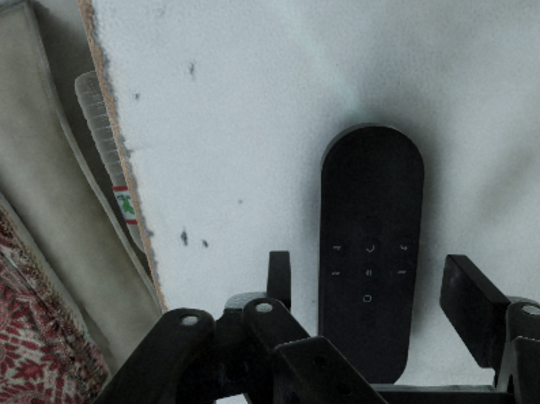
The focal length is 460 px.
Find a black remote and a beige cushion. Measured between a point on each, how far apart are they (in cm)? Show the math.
Black remote: at (352, 182), depth ≈ 15.5 cm
Beige cushion: at (15, 79), depth ≈ 36.9 cm
Difference in the image plane ≈ 26.2 cm
Depth difference = 36.9 - 15.5 = 21.4 cm
Total distance = sqrt(difference in the image plane^2 + depth difference^2) = sqrt(26.2^2 + 21.4^2) = 33.8 cm
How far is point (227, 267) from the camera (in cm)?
17.9
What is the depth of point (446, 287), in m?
0.163
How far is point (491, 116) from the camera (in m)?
0.164
